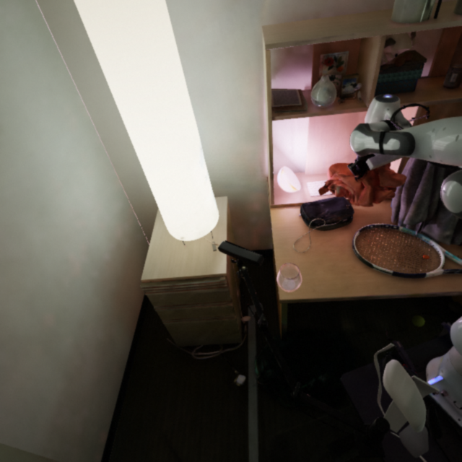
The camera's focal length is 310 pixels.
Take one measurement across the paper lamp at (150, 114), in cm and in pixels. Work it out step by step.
Real span ≈ 24.6 cm
Edge pixels: (124, 125), (189, 99)
Span in the image = √((189 - 124)² + (125 - 99)²) = 70 px
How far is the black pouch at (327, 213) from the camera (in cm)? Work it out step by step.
Real span ≈ 24.6 cm
Edge pixels: (302, 219), (352, 209)
Span in the image = √((352 - 302)² + (219 - 209)²) = 51 px
Distance = focal length · real span / span in the image = 310 · 24.6 / 51 = 149.5 cm
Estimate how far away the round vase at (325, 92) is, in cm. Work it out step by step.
Real span ≈ 9.9 cm
Edge pixels: (315, 85), (334, 100)
Span in the image = √((334 - 315)² + (100 - 85)²) = 24 px
Distance = focal length · real span / span in the image = 310 · 9.9 / 24 = 127.9 cm
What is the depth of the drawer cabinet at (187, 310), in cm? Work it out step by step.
Real span ≈ 40.6 cm
Edge pixels: (157, 313), (233, 307)
Span in the image = √((233 - 157)² + (313 - 307)²) = 76 px
Distance = focal length · real span / span in the image = 310 · 40.6 / 76 = 165.6 cm
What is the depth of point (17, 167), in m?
1.099
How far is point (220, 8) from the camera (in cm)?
124.7
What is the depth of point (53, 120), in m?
1.305
